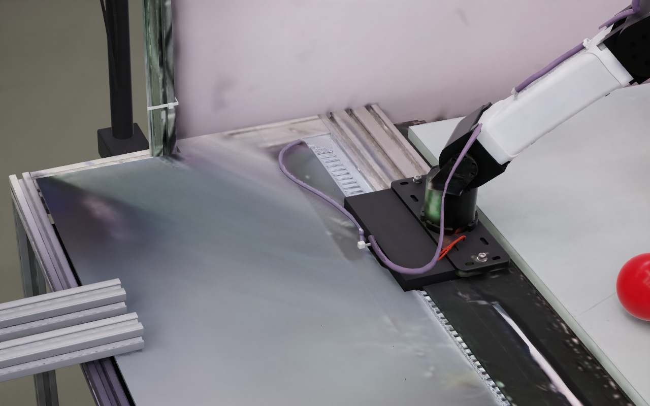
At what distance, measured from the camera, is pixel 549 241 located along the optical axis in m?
1.748

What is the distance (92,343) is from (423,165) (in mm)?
558

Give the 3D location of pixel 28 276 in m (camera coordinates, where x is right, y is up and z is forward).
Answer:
(-0.395, -0.098, 1.910)

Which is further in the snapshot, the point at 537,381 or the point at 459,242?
the point at 459,242

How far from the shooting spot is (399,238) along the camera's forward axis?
1.710 metres

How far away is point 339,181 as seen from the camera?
6.035ft

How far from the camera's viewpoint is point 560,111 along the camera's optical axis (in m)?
1.580

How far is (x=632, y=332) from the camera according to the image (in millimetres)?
1608

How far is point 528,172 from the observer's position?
187.5cm

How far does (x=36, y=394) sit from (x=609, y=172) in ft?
2.832

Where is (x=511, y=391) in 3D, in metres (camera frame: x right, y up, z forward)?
(0.197, -0.199, 1.513)

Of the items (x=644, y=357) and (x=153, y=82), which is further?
(x=153, y=82)

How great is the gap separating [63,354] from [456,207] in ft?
1.613

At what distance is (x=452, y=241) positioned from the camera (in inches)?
66.94

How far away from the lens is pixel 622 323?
1.621 m

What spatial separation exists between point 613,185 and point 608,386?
1.319 feet

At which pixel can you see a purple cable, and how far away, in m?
[352, 219], 1.759 m

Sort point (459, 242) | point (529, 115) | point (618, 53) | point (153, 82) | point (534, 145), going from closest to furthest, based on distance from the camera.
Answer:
1. point (618, 53)
2. point (529, 115)
3. point (459, 242)
4. point (153, 82)
5. point (534, 145)
